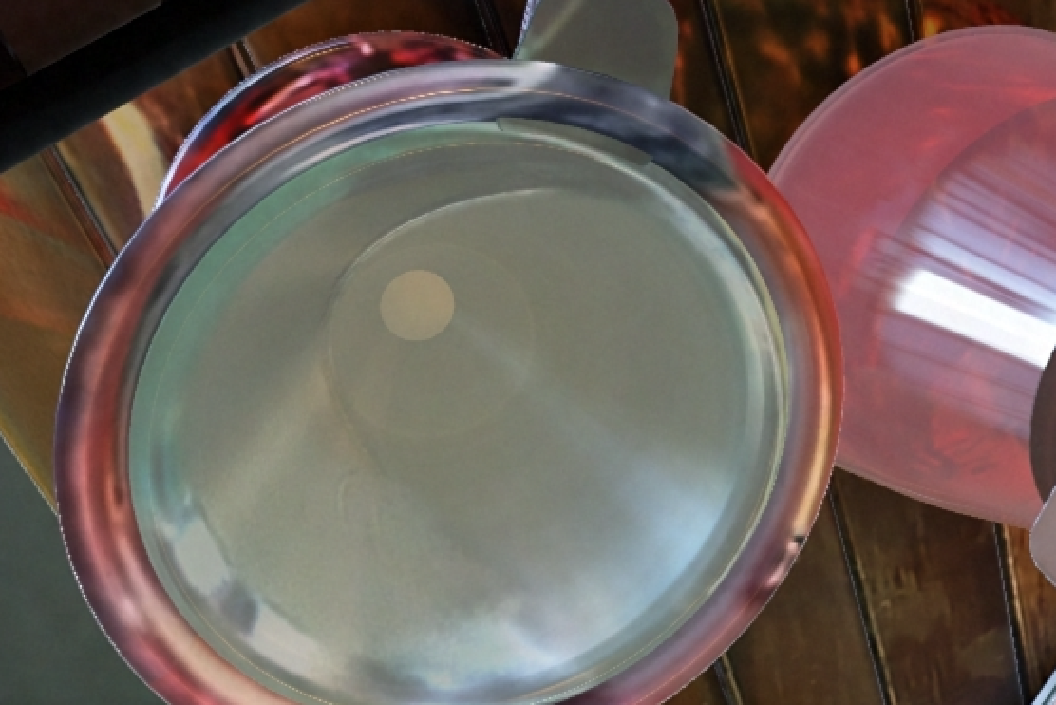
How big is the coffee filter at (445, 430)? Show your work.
True size: about 10.0 cm
Edge pixels: (157, 575), (759, 274)
Apparent size = sqrt((759 - 157)^2 + (575 - 274)^2) = 673 px
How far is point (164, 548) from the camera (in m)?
0.144
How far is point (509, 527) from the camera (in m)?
0.191
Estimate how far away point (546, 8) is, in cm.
13.0
